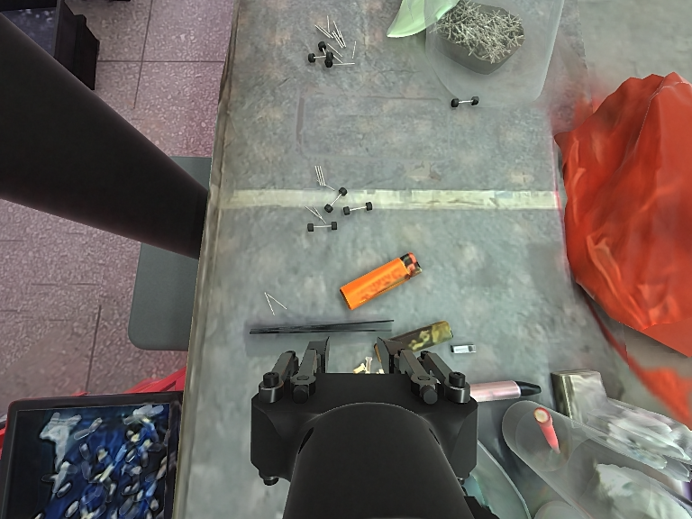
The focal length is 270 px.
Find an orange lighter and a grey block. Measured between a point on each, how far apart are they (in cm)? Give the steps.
Orange lighter: at (377, 286), depth ≈ 26.1 cm
Grey block: at (570, 404), depth ≈ 24.1 cm
Offset across the image ≈ 20.0 cm
Depth offset = 26.1 - 24.1 = 2.0 cm
Straight-line distance = √(offset across the image² + depth offset²) = √(20.0² + 2.0²) = 20.1 cm
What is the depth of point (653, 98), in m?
0.218
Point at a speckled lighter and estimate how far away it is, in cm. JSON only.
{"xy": [427, 341], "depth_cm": 25.4}
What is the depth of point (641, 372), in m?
0.262
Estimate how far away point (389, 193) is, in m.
0.289
